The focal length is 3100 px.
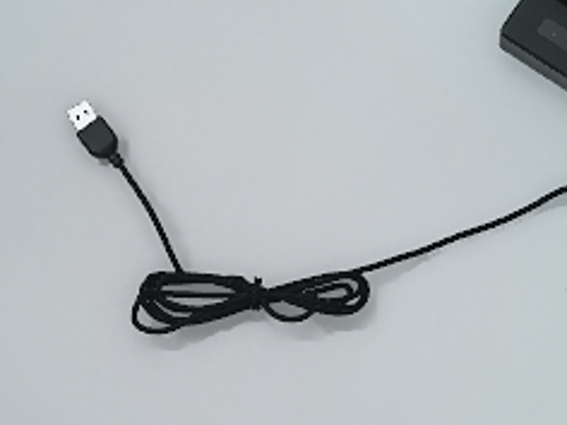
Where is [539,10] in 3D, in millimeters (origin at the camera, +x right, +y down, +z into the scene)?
(125, -98, 1522)

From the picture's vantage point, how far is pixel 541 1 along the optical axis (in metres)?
1.523

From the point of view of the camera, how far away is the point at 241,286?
151.1 centimetres

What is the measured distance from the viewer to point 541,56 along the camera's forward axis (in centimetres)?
151.7

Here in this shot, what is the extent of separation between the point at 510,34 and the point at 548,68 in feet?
0.082

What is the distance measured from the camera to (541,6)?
4.995ft

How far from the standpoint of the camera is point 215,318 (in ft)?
4.958

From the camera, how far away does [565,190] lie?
4.987 ft

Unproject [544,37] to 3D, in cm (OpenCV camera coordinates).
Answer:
(12.7, -8.5, 151.9)

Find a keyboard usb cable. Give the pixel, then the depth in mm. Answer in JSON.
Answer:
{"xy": [99, 130], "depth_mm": 1531}

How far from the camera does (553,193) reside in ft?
4.989

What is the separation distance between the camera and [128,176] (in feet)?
5.000
